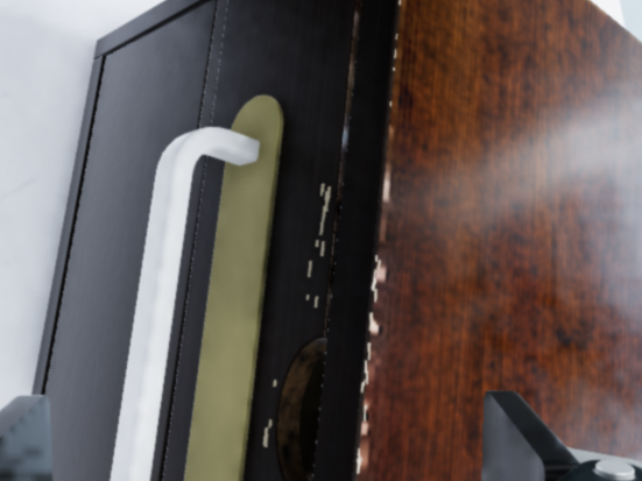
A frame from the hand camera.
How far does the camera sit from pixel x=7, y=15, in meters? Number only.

0.357

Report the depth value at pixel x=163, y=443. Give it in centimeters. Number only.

26.5

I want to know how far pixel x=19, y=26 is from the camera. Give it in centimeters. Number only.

36.0

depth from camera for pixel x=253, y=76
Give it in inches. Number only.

10.8

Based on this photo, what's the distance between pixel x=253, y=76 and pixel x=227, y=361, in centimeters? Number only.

10.0

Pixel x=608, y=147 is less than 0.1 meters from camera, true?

No.

